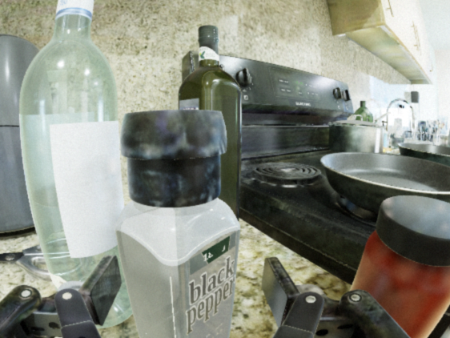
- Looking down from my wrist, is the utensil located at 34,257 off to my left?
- Yes
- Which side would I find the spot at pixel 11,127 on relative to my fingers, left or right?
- Left
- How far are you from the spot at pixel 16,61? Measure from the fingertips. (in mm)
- 347 millimetres
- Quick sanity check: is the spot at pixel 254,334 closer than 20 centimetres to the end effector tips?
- Yes
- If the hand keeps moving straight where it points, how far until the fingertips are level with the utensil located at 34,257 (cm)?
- 7.8 centimetres
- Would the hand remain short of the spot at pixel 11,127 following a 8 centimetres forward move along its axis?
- Yes
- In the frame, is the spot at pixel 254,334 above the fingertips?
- No
